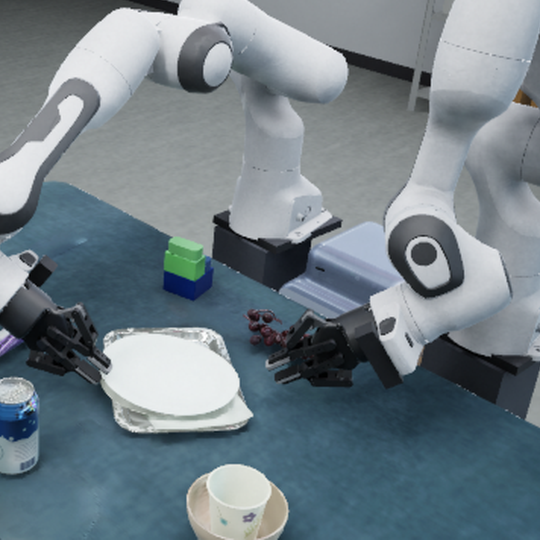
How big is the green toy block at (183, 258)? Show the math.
True span ≈ 7.2 cm
Edge pixels: (165, 252), (204, 265)
Apparent span = √((204 - 165)² + (265 - 252)²) = 41 px
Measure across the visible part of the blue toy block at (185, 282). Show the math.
True span ≈ 9.1 cm
Edge pixels: (165, 290), (213, 273)
Apparent span = √((213 - 165)² + (290 - 273)²) = 51 px
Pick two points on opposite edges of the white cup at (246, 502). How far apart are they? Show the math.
True span ≈ 6.5 cm
Edge pixels: (209, 502), (266, 502)
Apparent span = 266 - 209 = 57 px
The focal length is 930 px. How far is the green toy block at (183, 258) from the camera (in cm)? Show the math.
Depth = focal length · true span / apparent span = 930 · 7.2 / 41 = 163.3 cm
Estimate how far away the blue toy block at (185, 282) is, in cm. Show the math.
Depth = focal length · true span / apparent span = 930 · 9.1 / 51 = 165.9 cm
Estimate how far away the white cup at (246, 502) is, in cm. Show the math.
Depth = focal length · true span / apparent span = 930 · 6.5 / 57 = 106.1 cm
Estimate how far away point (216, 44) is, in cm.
139.6
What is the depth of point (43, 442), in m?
1.259
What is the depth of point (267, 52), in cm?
157.6
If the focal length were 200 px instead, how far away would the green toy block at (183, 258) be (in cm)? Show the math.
Depth = focal length · true span / apparent span = 200 · 7.2 / 41 = 35.1 cm
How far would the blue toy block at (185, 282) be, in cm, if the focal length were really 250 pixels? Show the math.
Depth = focal length · true span / apparent span = 250 · 9.1 / 51 = 44.6 cm
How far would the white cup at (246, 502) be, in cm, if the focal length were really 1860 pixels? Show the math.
Depth = focal length · true span / apparent span = 1860 · 6.5 / 57 = 212.1 cm
